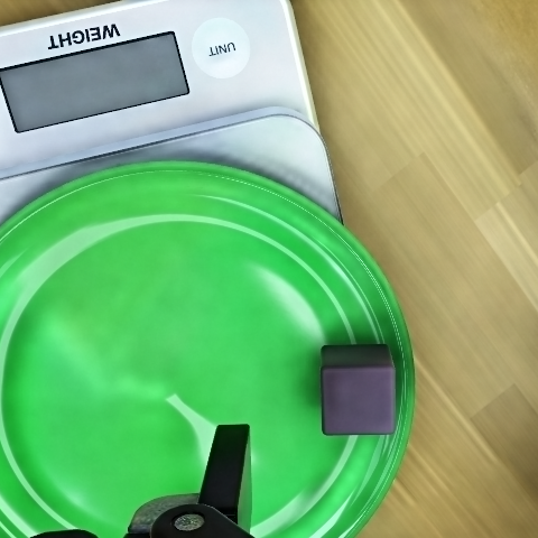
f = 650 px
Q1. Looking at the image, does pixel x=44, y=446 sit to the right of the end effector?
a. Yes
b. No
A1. b

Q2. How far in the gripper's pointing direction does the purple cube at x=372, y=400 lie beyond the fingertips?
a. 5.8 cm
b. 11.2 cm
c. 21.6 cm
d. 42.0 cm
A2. a

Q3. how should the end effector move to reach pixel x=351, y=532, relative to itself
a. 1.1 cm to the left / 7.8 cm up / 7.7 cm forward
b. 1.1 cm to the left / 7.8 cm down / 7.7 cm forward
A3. b

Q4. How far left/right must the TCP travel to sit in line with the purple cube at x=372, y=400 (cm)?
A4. 0.6 cm to the left

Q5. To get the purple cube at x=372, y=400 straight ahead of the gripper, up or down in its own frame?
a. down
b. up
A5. a

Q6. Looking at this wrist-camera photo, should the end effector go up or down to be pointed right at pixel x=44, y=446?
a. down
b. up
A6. a

